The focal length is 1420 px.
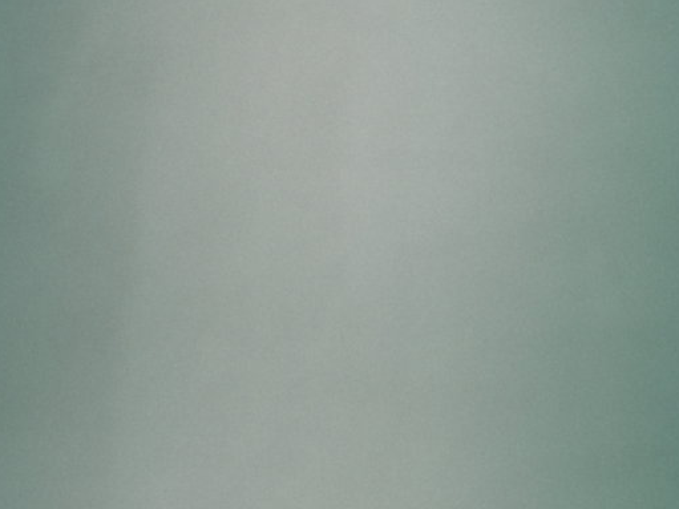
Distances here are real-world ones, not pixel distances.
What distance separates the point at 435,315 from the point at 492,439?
0.044ft

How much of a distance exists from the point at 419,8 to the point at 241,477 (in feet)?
0.172

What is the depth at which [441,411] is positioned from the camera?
0.136m

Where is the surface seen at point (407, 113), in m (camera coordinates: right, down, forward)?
(0.007, -0.015, 0.146)

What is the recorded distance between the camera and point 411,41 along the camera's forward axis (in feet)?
0.488

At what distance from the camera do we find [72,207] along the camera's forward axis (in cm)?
14.5

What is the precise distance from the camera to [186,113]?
148mm

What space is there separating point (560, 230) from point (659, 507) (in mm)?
28

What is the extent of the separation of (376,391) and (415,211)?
0.74 inches

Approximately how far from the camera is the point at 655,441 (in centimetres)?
13.4

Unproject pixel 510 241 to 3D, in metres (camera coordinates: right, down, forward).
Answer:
(0.017, -0.001, 0.141)

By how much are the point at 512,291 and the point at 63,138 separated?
0.049 m

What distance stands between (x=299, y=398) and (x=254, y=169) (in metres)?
0.024

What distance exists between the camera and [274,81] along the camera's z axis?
0.486 ft

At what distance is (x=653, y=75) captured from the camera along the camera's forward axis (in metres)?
0.146

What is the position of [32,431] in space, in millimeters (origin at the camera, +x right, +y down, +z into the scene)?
(-30, 17, 138)

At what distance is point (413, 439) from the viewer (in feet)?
0.444

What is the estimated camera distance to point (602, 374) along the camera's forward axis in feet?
0.447
